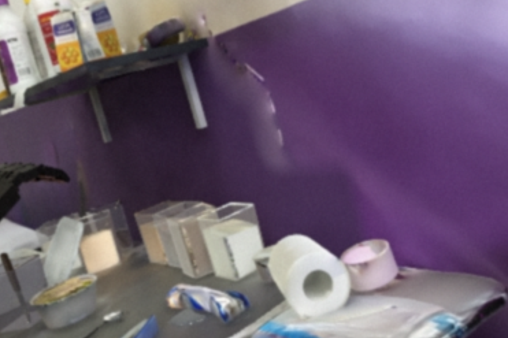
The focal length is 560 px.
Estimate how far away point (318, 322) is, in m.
0.79
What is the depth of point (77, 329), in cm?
111.4
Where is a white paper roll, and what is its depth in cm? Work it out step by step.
Location: (308, 297)
Edge pixels: (282, 292), (336, 257)
Span in pixels = √((336 − 282)² + (292 − 257)²) = 64 px
True span ≈ 9.5 cm
Distance = focal length × true span / span in pixels = 560 × 9.5 / 64 = 83.1 cm
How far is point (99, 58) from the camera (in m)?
1.08
